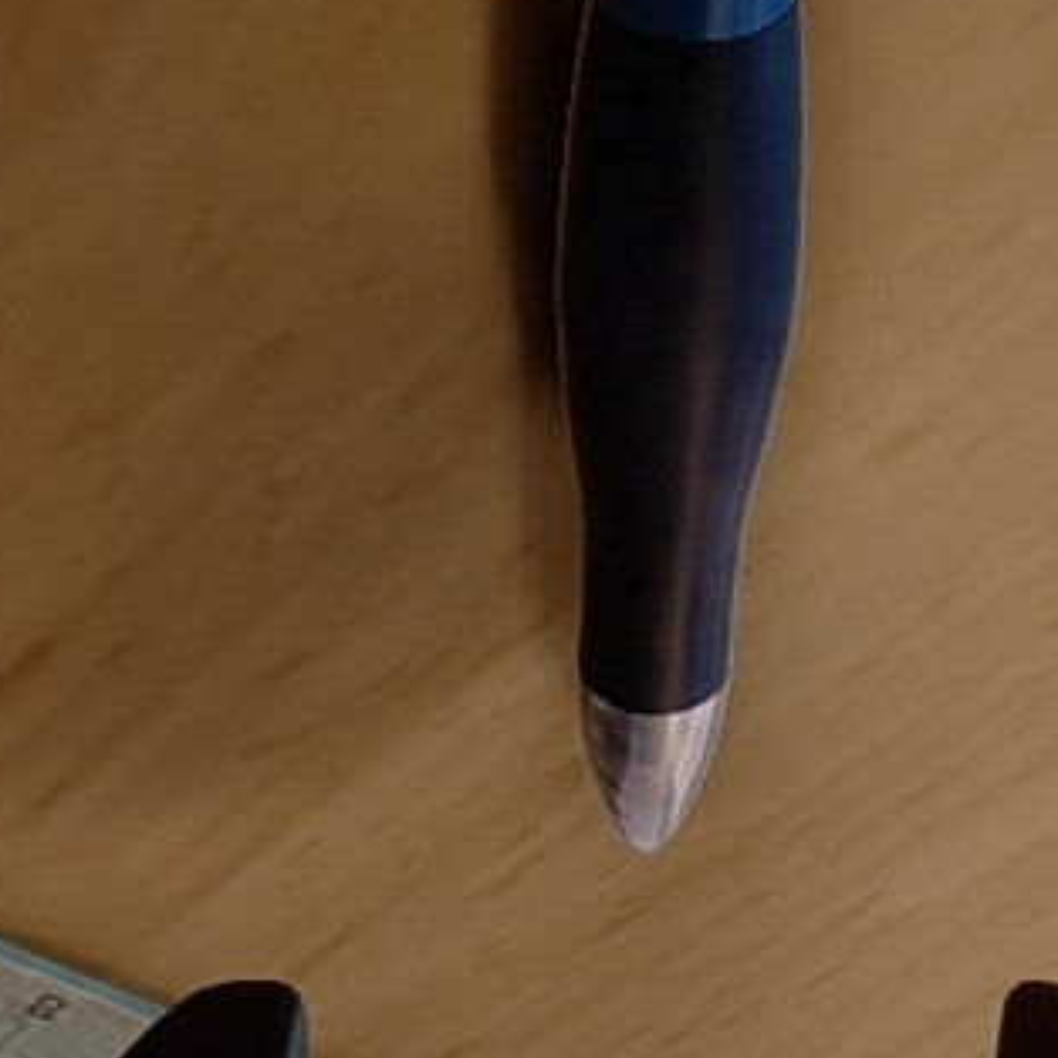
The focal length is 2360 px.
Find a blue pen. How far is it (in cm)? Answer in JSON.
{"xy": [701, 224], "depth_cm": 11.1}
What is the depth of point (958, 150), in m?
0.124
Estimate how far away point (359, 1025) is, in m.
0.184
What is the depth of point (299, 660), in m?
0.151
